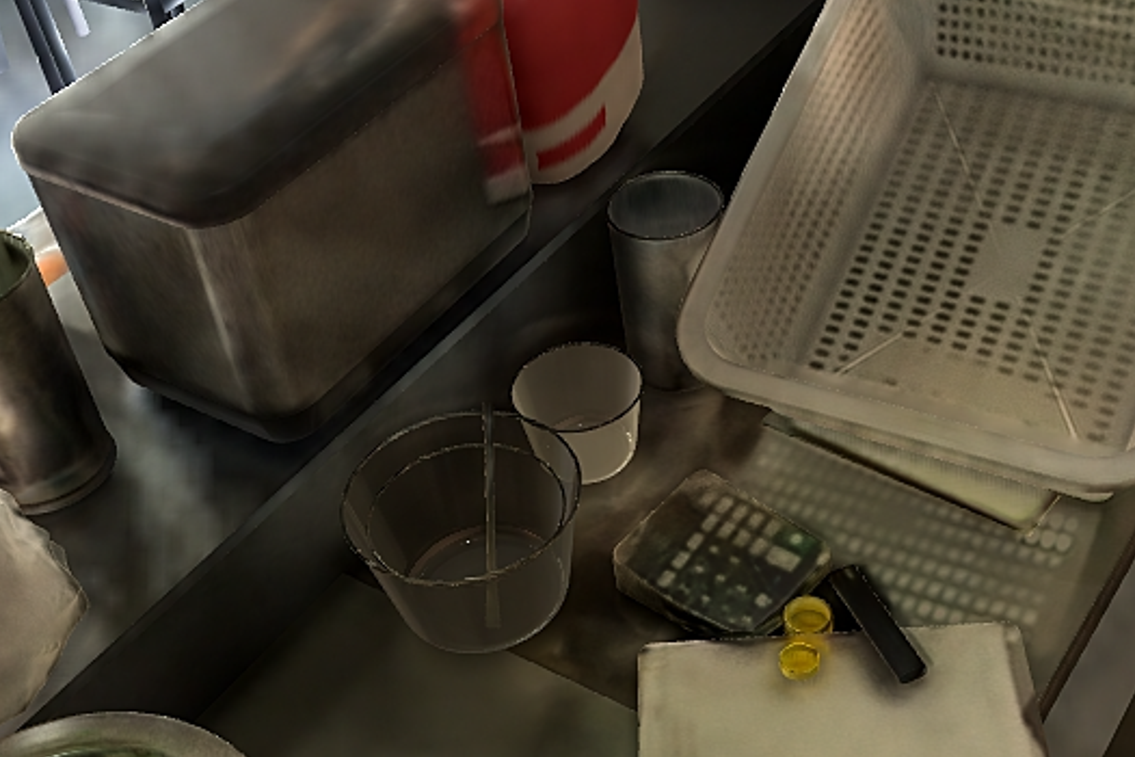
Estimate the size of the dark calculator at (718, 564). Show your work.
Actual size ~ 12.7 cm
Edges: (645, 519), (786, 606)
Size in the image = sqrt((786 - 645)**2 + (606 - 519)**2) = 166 px
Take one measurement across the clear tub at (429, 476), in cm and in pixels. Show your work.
Actual size ~ 18.3 cm
Edges: (460, 410), (460, 652)
Size in the image = 652 - 410 = 242 px
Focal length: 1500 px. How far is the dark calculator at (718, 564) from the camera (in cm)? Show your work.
Depth = focal length * actual size / size in the image = 1500 * 12.7 / 166 = 114.8 cm
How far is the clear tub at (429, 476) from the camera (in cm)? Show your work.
Depth = focal length * actual size / size in the image = 1500 * 18.3 / 242 = 113.4 cm
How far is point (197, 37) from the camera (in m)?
1.075
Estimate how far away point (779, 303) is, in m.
1.233
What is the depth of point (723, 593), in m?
1.092
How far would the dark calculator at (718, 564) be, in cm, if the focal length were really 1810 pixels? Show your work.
Depth = focal length * actual size / size in the image = 1810 * 12.7 / 166 = 138.5 cm
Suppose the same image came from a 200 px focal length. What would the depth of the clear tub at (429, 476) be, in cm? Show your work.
Depth = focal length * actual size / size in the image = 200 * 18.3 / 242 = 15.1 cm
